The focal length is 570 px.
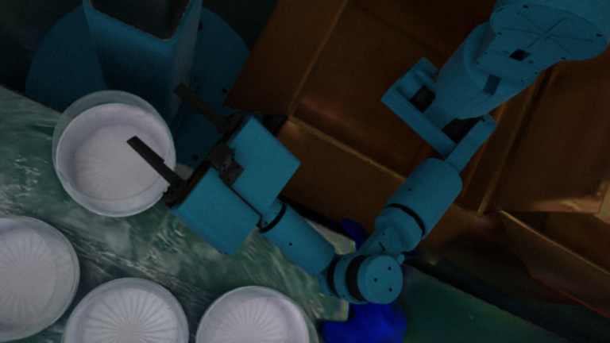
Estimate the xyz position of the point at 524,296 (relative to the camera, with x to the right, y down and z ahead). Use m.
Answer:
(0.676, 0.385, 1.753)

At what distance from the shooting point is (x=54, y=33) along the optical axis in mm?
1343

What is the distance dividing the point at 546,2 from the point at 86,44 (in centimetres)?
118.1

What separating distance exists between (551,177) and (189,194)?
85.2 cm

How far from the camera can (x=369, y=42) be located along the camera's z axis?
1856 mm

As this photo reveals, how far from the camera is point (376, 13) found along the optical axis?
6.110 feet

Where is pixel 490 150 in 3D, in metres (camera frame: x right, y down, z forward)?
(0.437, -0.050, 1.342)

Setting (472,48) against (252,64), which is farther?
(252,64)

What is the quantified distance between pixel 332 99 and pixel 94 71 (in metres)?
0.732

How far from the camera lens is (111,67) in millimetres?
1022

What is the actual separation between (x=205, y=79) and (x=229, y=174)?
826 mm

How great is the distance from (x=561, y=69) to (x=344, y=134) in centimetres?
67.4

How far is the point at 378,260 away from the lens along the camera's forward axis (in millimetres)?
654

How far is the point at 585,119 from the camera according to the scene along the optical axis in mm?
1208

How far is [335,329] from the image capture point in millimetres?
903

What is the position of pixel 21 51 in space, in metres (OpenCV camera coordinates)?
(-0.790, -0.336, 1.588)

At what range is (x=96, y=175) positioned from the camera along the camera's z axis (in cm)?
86.8

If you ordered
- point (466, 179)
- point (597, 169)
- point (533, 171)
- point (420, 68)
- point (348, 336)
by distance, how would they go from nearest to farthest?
point (420, 68) < point (348, 336) < point (597, 169) < point (533, 171) < point (466, 179)

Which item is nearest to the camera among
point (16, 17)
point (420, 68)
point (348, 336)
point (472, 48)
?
point (472, 48)

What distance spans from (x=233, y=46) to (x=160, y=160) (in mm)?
887

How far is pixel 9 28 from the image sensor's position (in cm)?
159.0

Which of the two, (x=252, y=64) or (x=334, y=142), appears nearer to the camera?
(x=334, y=142)

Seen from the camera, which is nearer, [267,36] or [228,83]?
[267,36]
